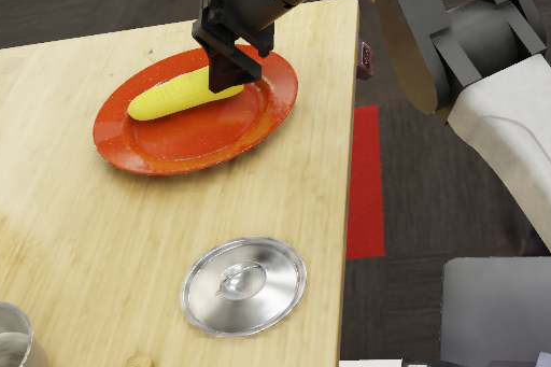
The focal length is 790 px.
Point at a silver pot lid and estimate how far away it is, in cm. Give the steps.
Position in the image: (245, 278)
Endpoints: (181, 307), (305, 265)
Size in the image = √((305 − 181)² + (307 − 265)²) = 131 px
Real size ≈ 12.1 cm
Depth = focal length × real size / size in the image = 790 × 12.1 / 131 = 73.0 cm
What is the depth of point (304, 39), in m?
1.049
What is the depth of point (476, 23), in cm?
54.1
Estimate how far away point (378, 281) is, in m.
1.766
